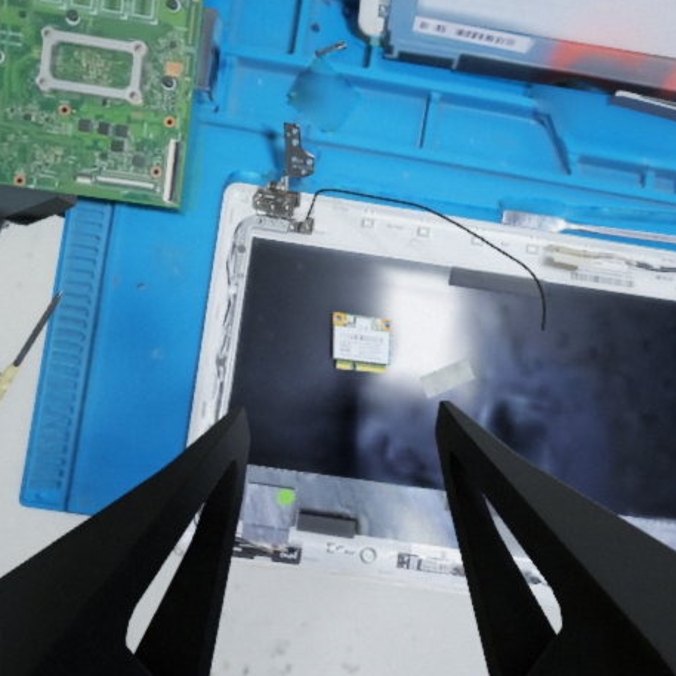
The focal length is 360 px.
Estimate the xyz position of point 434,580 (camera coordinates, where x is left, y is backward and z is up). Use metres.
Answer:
(-0.052, -0.195, -0.131)

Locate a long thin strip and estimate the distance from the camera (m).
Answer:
(645, 102), 0.184 m

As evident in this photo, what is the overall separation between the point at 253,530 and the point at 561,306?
20.4 cm

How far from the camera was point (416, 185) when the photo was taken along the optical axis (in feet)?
0.634

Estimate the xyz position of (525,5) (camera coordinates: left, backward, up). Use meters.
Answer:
(-0.085, -0.158, 0.151)

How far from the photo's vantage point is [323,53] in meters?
0.194

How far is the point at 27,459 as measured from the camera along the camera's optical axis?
7.77 inches

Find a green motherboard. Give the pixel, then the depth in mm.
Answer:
[86,110], 174 mm

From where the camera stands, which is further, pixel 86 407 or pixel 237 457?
pixel 86 407

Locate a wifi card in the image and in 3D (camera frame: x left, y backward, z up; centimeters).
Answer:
(357, 348), at (-1.0, -18.7, -0.5)

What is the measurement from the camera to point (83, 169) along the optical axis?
0.574ft

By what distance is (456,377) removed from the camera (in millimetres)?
191

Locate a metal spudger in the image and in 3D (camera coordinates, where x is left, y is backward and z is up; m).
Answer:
(553, 222), at (-0.117, -0.190, 0.063)

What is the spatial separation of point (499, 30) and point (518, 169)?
64mm

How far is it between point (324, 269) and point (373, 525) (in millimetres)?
140

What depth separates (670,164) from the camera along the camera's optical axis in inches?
7.46

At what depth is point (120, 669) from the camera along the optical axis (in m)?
0.053

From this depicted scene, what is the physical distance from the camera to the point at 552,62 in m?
0.179

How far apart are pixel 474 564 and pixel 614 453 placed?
15.8 cm

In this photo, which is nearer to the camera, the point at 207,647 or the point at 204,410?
the point at 207,647

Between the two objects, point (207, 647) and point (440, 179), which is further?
point (440, 179)
